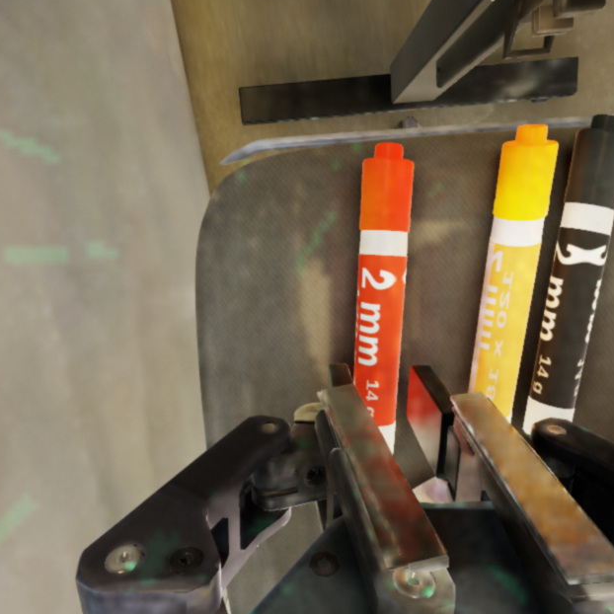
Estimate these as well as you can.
distance from the orange marker at 522,239 to the black marker at 596,169 is roughly 3.2 centimeters
Out of the red marker at 376,299 and point 107,558, closest to the camera is point 107,558.
The z-distance from the camera to the orange marker at 522,239 is 16.0 centimeters.
The straight-line distance between the red marker at 376,299 and point 396,81 is 70.9 centimeters.
